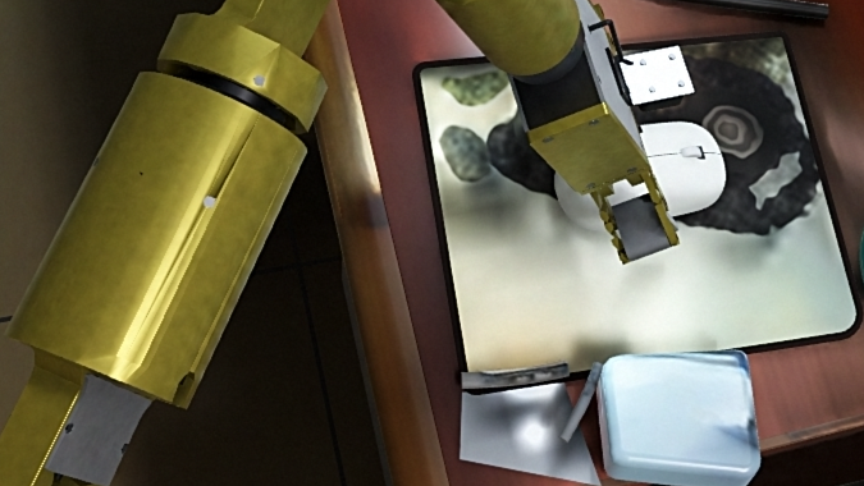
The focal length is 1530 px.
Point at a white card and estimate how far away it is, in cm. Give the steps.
Position in the image: (489, 422)
Edges: (530, 473), (533, 387)
Apparent size = √((533 - 530)² + (473 - 387)²) = 86 px
Real size ≈ 4.8 cm
Distance = focal length × real size / apparent size = 1530 × 4.8 / 86 = 85.4 cm
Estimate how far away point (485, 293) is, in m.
0.877
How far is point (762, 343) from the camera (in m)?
0.895
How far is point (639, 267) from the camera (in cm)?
90.0
